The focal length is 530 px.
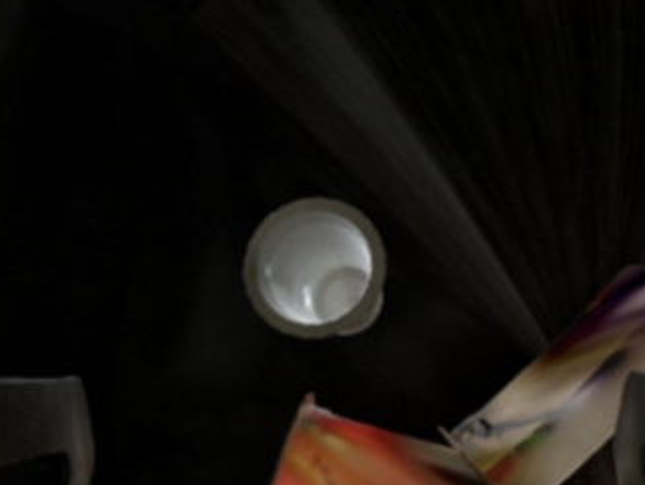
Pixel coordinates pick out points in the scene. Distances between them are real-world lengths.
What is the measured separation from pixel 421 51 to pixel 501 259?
9.9 cm

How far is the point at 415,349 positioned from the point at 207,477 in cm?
9.3

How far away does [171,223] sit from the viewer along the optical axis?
22.1 cm

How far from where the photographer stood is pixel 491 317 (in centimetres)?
18.7

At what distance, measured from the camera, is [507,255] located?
0.630 feet

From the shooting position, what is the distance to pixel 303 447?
13.7 cm

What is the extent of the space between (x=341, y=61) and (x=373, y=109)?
0.030 m

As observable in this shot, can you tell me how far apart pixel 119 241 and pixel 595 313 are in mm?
177

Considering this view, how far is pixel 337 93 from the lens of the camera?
0.735 ft

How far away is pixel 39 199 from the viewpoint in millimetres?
157

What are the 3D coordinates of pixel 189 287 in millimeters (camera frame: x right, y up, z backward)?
(-54, -19, -212)

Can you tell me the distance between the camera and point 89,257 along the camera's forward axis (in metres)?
0.187

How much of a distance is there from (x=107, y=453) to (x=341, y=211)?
138 millimetres

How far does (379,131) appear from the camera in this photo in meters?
0.215

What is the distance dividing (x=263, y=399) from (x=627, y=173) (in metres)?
0.168

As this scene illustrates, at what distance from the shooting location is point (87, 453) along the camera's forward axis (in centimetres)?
6.8

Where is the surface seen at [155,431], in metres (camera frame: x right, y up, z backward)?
(-0.066, -0.076, -0.197)

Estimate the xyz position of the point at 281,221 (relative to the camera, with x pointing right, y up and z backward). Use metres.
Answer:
(-0.012, 0.006, -0.151)
